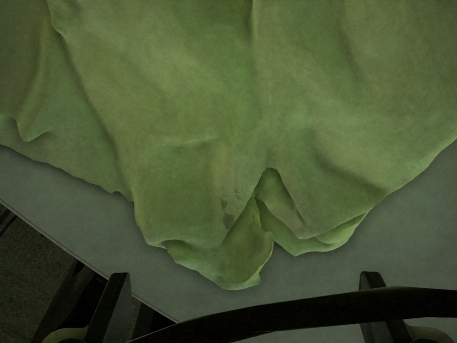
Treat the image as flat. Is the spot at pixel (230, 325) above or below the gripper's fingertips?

Below

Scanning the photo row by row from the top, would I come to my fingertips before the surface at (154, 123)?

No

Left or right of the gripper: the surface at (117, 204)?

left

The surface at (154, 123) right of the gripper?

No

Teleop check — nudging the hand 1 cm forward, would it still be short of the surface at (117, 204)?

Yes

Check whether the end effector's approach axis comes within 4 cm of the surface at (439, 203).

No

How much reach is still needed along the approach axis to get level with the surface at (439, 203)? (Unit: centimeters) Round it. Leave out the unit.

3

